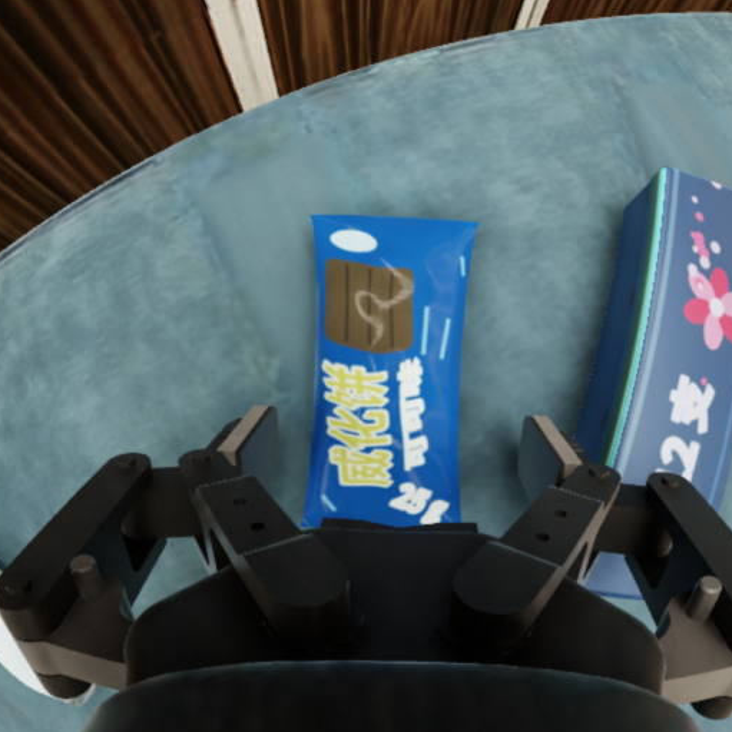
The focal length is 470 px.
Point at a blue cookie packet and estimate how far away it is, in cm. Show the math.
Location: (391, 417)
Opposite edges: (315, 370), (459, 375)
Apparent size = sqrt((459 - 315)**2 + (375 - 370)**2) = 144 px
Physical size ~ 4.7 cm
Distance from the camera = focal length * physical size / apparent size = 470 * 4.7 / 144 = 15.3 cm
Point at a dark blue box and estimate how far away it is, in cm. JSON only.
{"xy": [695, 426], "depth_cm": 13.1}
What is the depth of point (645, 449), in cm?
13.0
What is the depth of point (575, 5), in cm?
64.8
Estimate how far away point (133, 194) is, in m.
0.19
